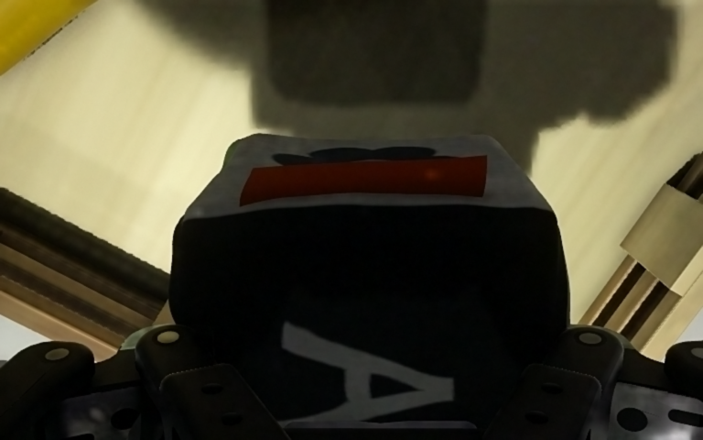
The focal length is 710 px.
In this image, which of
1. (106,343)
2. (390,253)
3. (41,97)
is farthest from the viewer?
(41,97)

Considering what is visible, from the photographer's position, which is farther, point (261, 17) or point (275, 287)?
point (261, 17)

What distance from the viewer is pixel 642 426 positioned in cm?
12.9

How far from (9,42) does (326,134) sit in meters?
0.12

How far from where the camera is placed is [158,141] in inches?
10.96

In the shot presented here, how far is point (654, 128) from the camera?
0.913ft

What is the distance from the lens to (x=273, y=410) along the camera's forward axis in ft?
0.47

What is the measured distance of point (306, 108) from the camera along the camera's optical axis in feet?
0.90

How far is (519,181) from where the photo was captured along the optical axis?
0.486 ft

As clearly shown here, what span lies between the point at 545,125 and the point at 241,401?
8.10 inches

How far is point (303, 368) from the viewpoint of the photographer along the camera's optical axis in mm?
140

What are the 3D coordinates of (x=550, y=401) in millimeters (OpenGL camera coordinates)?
(29, -26, -104)

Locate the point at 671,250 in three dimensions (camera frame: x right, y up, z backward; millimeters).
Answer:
(115, -11, -256)

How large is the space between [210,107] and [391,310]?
163 millimetres

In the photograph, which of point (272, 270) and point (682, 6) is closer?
point (272, 270)

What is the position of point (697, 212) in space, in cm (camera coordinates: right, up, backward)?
(12.3, 0.3, -25.4)

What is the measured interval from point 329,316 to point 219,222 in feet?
0.09

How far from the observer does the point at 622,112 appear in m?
0.28

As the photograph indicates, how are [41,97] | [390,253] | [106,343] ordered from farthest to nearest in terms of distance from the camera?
1. [41,97]
2. [106,343]
3. [390,253]

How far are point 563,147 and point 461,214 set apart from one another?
0.531ft

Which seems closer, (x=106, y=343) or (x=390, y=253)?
(x=390, y=253)

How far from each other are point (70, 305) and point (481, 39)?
184mm

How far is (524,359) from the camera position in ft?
0.46
